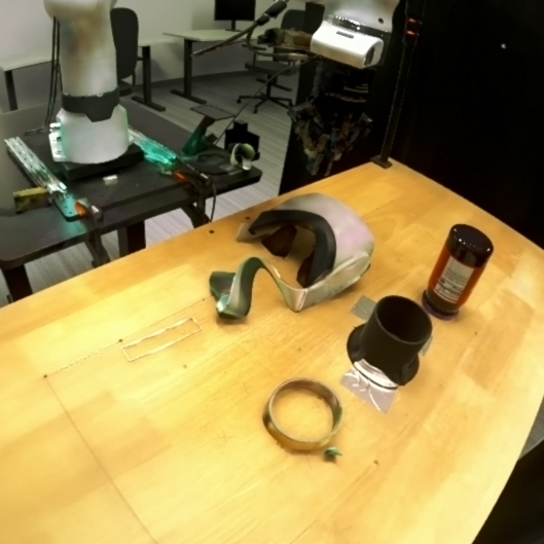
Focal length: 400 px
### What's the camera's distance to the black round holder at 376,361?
The depth of the black round holder at 376,361 is 18.6 inches.

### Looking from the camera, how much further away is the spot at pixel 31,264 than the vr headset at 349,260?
The spot at pixel 31,264 sits deeper in the scene than the vr headset at 349,260, by 45.7 inches.

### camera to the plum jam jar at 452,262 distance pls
From the look of it, the plum jam jar at 452,262 is 20.7 inches from the camera.

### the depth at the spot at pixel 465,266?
From the lens, the spot at pixel 465,266 is about 20.2 inches away.

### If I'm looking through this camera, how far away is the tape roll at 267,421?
The depth of the tape roll at 267,421 is 15.6 inches.

